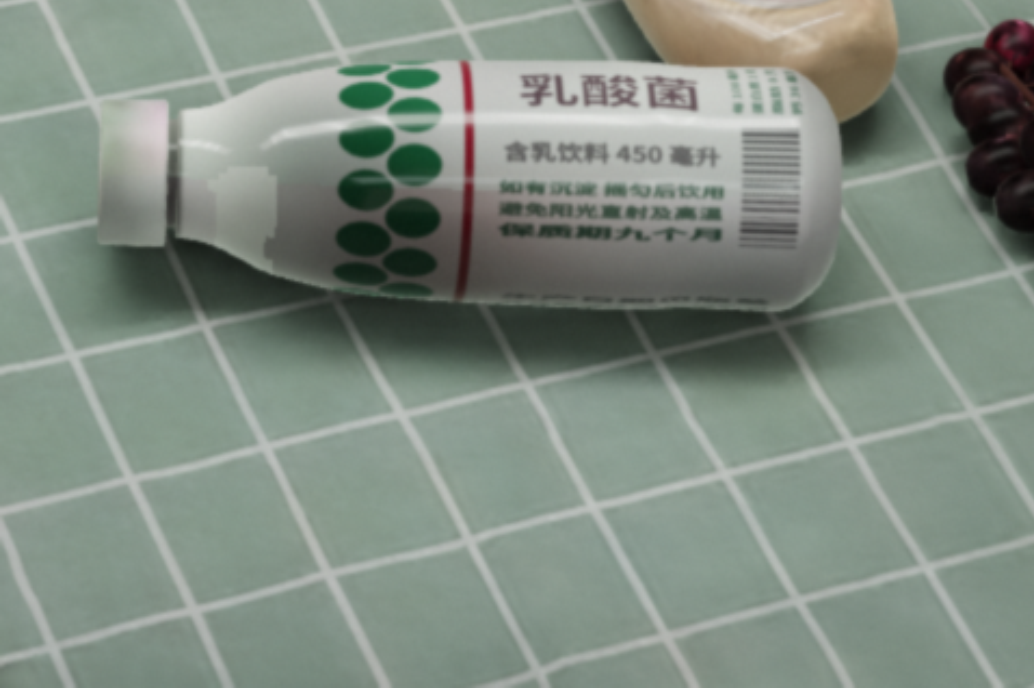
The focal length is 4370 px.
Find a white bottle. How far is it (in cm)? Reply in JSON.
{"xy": [665, 163], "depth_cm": 119.8}
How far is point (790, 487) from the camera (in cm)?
120.2
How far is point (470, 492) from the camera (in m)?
1.182
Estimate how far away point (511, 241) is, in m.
1.195
